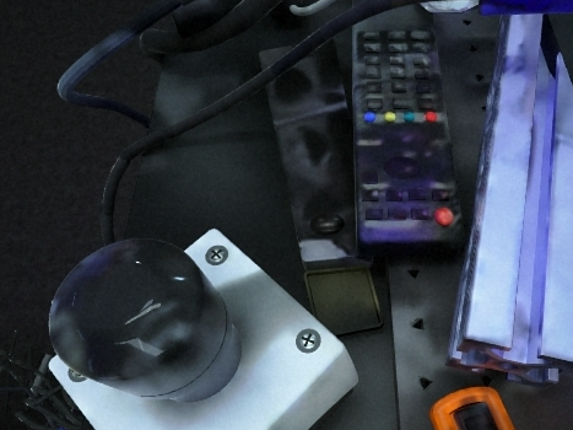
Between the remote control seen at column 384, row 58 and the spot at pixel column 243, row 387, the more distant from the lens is the remote control seen at column 384, row 58.
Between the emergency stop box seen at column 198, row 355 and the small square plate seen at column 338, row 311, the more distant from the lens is the small square plate.
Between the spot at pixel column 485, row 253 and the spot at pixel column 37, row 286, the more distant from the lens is the spot at pixel column 37, row 286.
